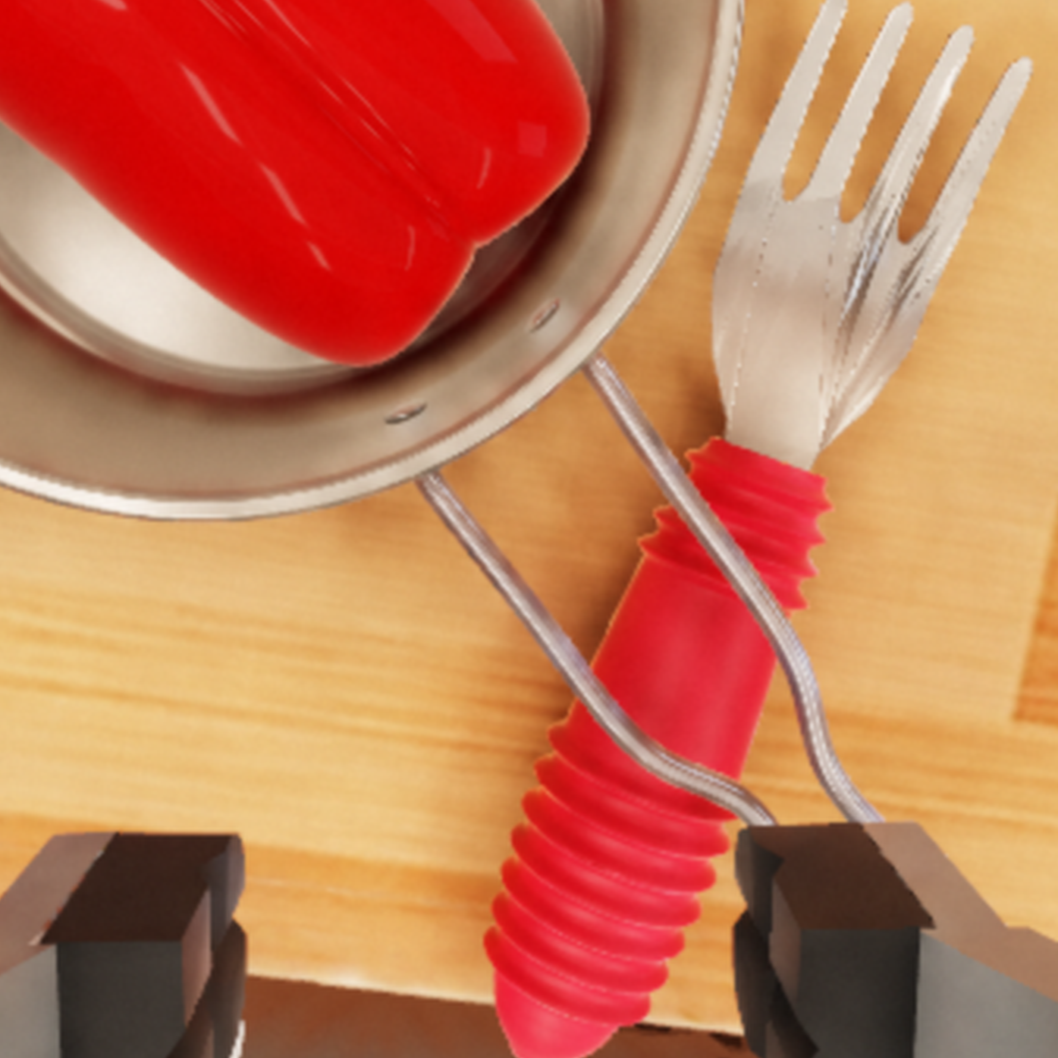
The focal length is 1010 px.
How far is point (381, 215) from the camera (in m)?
0.08
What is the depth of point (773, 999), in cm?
7.7
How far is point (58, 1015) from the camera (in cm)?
6.7
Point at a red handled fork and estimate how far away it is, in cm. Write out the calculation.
Location: (805, 381)
Opposite edges: (719, 255), (916, 338)
Apparent span = sqrt((916 - 719)^2 + (338 - 255)^2) = 214 px
True span ≈ 2.6 cm
Depth = focal length * true span / apparent span = 1010 * 2.6 / 214 = 12.3 cm
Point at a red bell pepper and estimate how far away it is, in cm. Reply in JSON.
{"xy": [252, 102], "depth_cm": 8.0}
